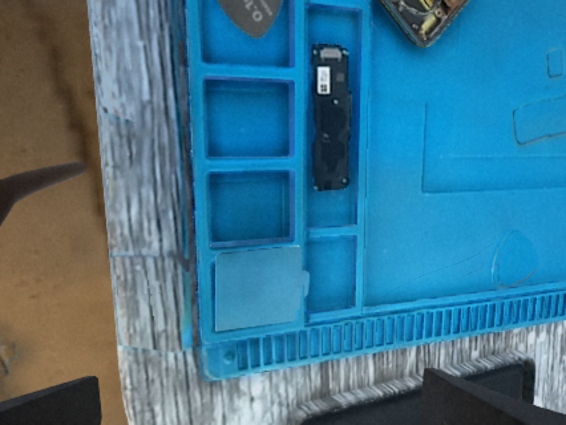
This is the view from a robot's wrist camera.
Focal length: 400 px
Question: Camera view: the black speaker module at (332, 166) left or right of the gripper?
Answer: right

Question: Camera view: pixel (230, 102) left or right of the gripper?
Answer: left

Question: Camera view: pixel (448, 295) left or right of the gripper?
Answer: right

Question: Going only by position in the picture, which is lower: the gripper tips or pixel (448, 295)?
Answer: the gripper tips

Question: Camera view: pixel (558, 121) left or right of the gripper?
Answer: right

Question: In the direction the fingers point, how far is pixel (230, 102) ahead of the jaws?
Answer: 92 millimetres

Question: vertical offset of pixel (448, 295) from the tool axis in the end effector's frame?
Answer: 23 millimetres down

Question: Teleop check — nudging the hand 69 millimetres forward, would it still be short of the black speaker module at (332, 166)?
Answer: yes

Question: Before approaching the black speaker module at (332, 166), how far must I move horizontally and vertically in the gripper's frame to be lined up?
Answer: 27 millimetres right; 56 millimetres up

